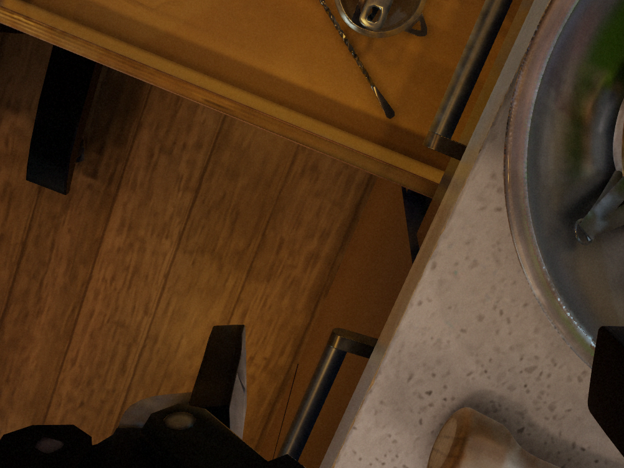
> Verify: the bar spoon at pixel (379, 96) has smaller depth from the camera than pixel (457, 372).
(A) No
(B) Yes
A
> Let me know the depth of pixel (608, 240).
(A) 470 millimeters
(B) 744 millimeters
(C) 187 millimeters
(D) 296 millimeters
D
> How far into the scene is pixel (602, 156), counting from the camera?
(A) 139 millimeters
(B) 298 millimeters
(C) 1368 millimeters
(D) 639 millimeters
B
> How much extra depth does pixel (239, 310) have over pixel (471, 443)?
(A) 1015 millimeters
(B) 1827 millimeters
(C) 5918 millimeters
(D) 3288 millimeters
A
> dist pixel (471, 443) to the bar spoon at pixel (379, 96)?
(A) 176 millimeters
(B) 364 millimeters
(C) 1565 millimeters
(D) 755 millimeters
B
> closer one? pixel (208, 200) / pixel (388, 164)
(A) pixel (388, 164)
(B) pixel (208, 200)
A
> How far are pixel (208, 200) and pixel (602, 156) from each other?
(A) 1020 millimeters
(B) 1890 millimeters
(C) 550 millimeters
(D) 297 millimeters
A
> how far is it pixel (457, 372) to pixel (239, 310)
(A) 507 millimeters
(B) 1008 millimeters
B
